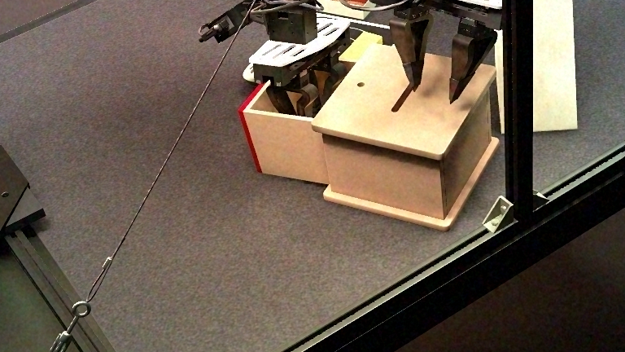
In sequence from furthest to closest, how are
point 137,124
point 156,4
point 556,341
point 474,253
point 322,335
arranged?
point 556,341 → point 156,4 → point 137,124 → point 474,253 → point 322,335

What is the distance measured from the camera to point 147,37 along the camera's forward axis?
156.4 cm

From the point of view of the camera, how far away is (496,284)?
1267 millimetres

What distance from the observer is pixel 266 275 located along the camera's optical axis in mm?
1207

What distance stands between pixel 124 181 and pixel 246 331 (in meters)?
0.290

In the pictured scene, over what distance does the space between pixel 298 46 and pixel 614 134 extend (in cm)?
36.9

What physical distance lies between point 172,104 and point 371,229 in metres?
0.349

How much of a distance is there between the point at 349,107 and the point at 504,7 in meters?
0.246

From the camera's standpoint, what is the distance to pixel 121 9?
5.333 ft

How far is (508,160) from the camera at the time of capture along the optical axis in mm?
1143

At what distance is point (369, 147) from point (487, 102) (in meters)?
0.152

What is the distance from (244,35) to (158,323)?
0.496m

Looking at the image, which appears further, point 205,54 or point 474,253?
point 205,54

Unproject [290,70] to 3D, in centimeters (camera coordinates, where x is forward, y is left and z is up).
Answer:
(121.7, 2.3, 11.0)

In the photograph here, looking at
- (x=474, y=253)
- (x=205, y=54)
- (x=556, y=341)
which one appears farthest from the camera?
(x=556, y=341)

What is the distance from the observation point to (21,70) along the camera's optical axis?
1547mm

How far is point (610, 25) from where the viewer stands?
144.5 cm

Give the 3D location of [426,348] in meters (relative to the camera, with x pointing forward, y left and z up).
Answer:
(2.076, -0.204, -0.308)

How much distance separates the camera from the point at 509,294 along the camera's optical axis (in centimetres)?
214.3

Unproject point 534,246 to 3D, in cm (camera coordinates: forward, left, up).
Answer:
(121.8, -23.3, -7.4)

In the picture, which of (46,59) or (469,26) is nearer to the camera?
(469,26)

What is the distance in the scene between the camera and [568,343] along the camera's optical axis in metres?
2.041

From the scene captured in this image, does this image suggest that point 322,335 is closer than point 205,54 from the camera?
Yes
